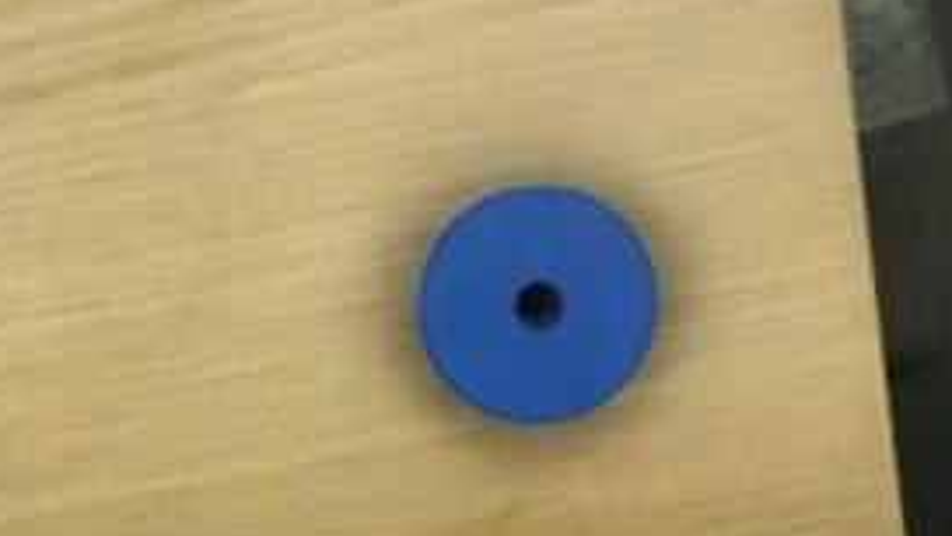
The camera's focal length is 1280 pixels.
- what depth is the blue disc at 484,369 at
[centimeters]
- ~19.7 centimeters
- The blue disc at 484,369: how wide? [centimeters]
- ~3.7 centimeters
